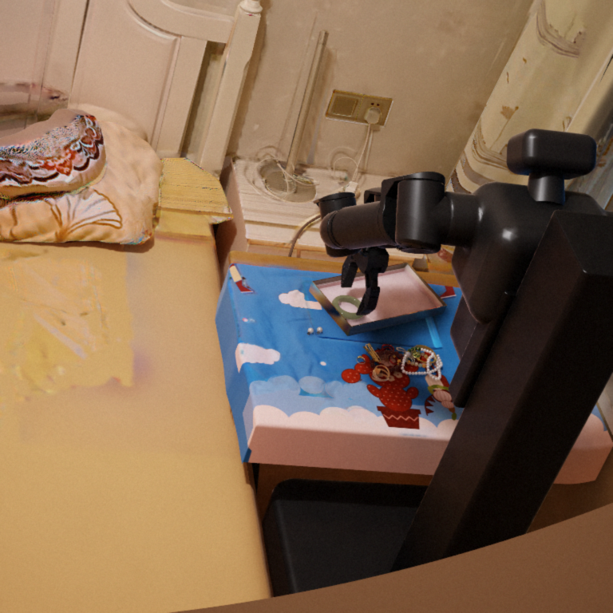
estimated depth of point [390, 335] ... 326cm
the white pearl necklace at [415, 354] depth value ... 320cm
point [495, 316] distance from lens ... 251cm
